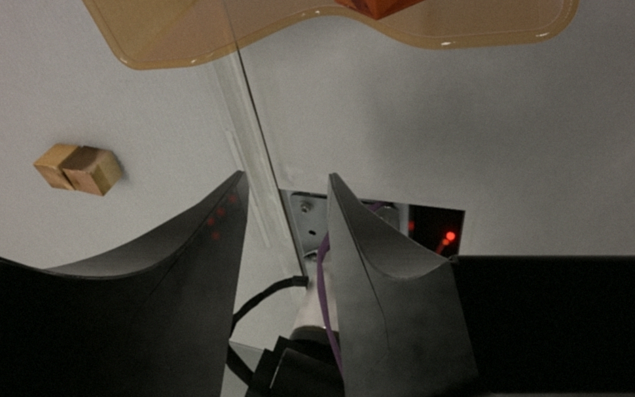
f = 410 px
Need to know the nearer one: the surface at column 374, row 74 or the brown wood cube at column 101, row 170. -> the surface at column 374, row 74
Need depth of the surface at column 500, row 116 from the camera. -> approx. 20.8 centimetres
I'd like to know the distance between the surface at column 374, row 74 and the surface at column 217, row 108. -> approx. 11.8 centimetres
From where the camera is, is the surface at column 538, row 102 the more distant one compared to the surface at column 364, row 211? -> yes
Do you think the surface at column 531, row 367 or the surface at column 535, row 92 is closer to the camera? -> the surface at column 531, row 367
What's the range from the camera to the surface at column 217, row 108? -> approx. 28.0 centimetres
